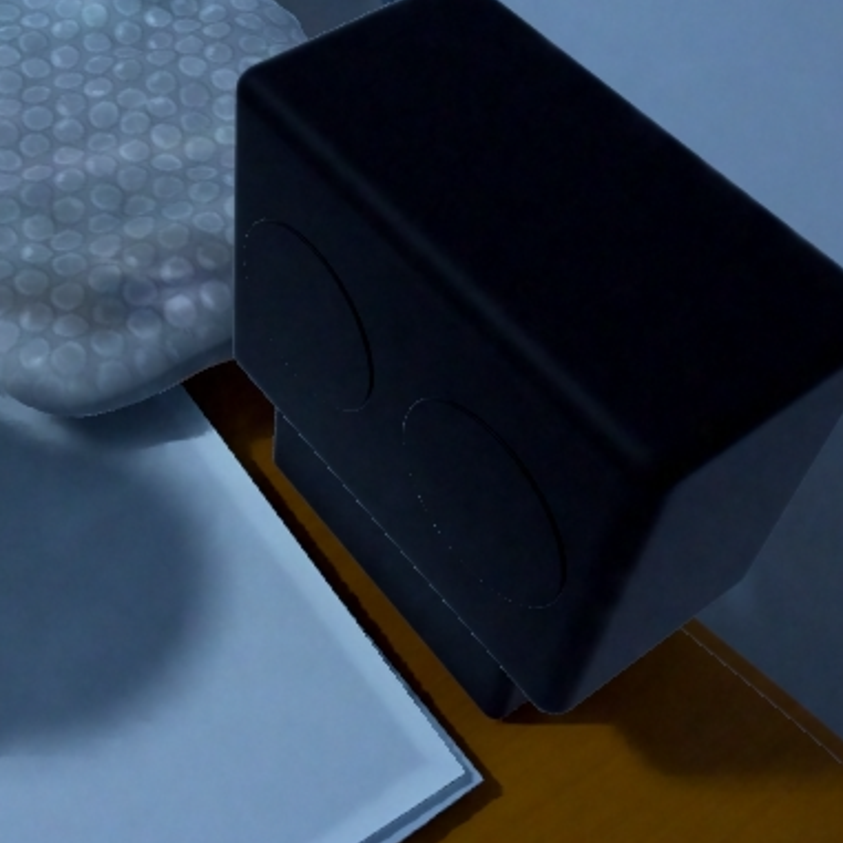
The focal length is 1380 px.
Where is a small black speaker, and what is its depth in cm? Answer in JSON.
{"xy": [540, 408], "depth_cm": 24.4}
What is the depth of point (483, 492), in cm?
27.4
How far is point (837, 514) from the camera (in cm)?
45.1
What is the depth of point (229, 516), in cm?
36.0
